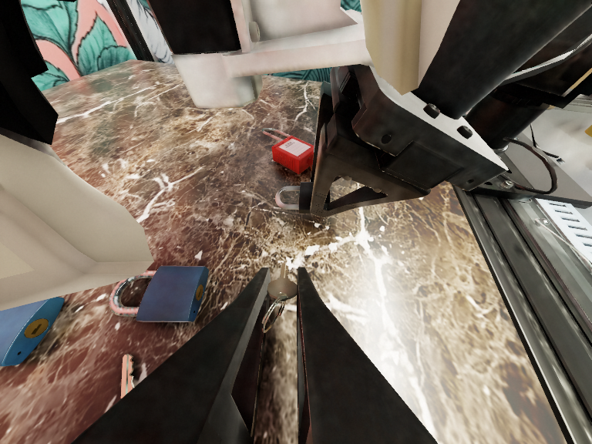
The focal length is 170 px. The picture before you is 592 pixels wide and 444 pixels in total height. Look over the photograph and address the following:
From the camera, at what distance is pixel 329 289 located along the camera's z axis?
0.141m

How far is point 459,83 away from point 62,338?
10.03 inches

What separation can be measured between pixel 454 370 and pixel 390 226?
0.113 metres

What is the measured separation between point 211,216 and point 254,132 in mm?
166

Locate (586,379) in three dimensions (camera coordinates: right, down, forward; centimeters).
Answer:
(19.0, 10.3, 11.4)

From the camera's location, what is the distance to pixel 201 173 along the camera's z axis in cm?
21.3

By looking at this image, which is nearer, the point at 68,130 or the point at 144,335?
the point at 144,335

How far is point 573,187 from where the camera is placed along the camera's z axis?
21.3cm

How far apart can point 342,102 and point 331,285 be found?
124 mm

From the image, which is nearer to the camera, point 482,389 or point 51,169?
point 51,169

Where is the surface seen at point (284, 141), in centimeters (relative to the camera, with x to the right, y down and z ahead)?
(-1.4, -10.3, 22.3)

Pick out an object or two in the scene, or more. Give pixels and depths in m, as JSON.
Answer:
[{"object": "red padlock", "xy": [291, 149], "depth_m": 0.213}, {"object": "black padlock", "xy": [304, 188], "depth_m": 0.161}, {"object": "blue padlock", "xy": [171, 286], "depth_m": 0.123}, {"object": "key", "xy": [288, 293], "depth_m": 0.091}]

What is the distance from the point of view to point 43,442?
0.091m

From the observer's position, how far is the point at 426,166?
0.224 ft

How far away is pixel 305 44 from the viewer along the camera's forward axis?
6.4 cm

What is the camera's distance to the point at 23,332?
0.106 meters

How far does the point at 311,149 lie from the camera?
21.3 centimetres

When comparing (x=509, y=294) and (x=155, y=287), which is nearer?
(x=155, y=287)
